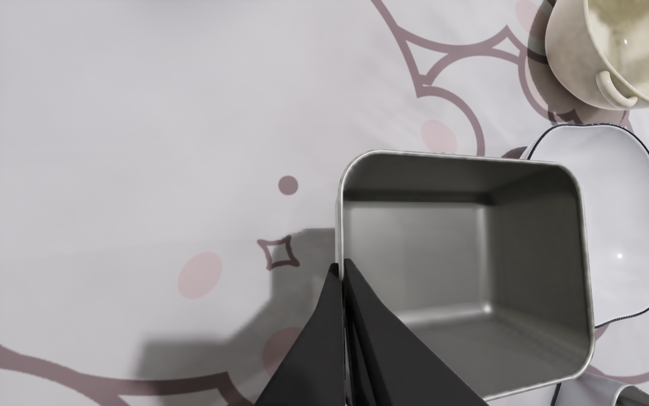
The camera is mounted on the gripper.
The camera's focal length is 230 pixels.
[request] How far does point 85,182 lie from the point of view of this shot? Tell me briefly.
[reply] I'd estimate 15.8 centimeters.
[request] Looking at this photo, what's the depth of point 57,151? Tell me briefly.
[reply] About 15.5 centimeters.
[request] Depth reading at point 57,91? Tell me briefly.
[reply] 15.8 centimeters from the camera.
